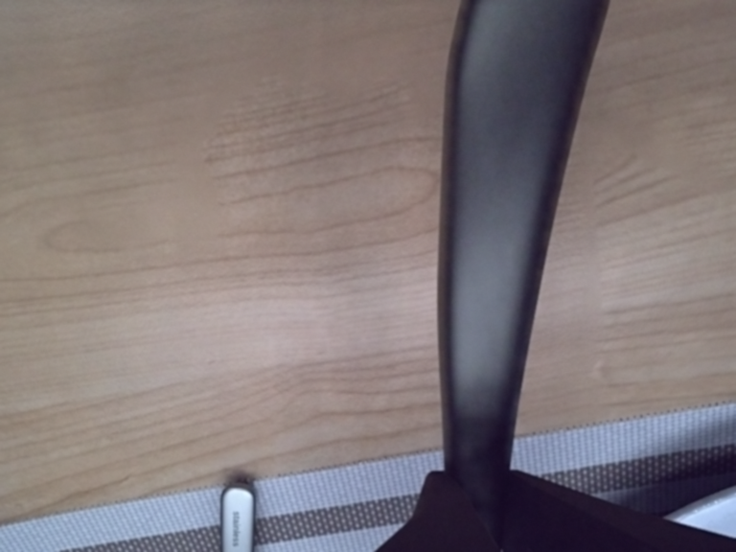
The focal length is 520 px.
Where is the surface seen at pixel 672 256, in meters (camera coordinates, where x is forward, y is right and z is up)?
(0.140, 0.081, 0.005)

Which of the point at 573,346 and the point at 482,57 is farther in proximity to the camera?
the point at 573,346

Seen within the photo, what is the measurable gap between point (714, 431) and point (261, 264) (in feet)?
0.47

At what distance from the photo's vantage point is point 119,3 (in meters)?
0.12

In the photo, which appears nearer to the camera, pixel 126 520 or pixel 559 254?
pixel 559 254

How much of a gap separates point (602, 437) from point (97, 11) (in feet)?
0.57

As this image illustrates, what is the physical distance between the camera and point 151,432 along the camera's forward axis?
0.524 ft

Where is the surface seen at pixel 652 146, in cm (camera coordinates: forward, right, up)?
(13.0, 7.0, 3.2)

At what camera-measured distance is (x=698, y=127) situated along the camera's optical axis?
12.8cm

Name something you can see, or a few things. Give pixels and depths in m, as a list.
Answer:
- table knife [488,315]: 0.075 m
- silver spoon [241,531]: 0.164 m

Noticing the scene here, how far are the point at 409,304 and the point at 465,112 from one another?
0.275 feet

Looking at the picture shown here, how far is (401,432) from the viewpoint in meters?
0.16

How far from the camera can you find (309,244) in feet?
0.46

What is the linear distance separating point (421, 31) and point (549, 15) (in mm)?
66

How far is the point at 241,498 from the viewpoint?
16.1 cm

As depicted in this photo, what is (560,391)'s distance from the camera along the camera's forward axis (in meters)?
0.15

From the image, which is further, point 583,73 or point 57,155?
point 57,155

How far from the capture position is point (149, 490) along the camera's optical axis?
168mm
